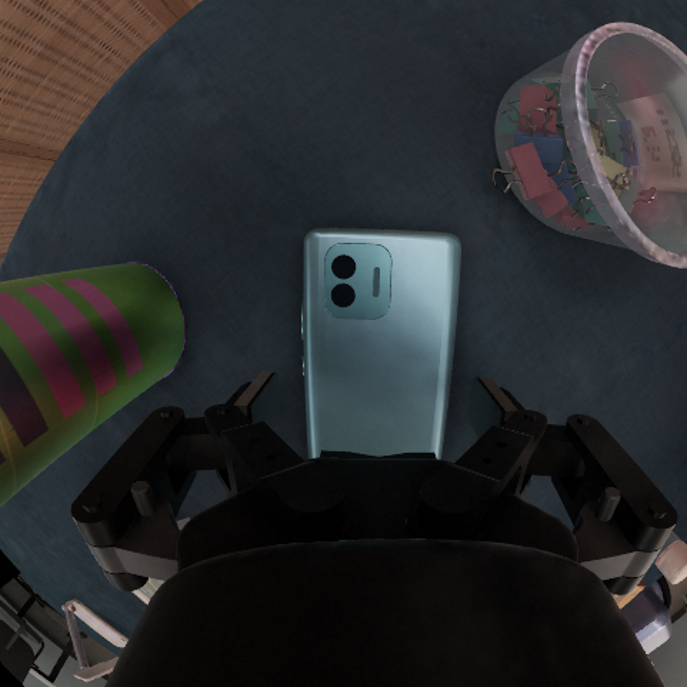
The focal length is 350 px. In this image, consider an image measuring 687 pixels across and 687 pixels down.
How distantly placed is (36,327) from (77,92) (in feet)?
2.739

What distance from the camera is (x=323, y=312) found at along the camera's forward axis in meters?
0.163

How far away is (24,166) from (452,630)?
111.0cm

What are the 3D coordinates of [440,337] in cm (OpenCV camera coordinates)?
(4.6, -0.2, 16.3)

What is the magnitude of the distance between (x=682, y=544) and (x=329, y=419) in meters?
0.259

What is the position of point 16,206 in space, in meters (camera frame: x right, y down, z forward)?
(-0.987, -0.369, 0.665)

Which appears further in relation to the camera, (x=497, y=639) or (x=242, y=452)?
(x=242, y=452)

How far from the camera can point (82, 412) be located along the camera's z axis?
98 millimetres

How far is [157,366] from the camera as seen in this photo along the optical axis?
0.154 metres

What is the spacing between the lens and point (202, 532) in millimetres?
60

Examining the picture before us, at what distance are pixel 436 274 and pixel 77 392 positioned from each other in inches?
6.03

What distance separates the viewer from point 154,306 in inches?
5.88

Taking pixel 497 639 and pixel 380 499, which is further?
pixel 380 499

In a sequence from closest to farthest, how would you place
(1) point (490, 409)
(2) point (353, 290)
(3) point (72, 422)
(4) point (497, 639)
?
(4) point (497, 639) < (3) point (72, 422) < (1) point (490, 409) < (2) point (353, 290)

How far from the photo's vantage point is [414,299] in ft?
0.520

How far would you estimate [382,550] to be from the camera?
2.9cm

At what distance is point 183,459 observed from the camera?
10.4 cm
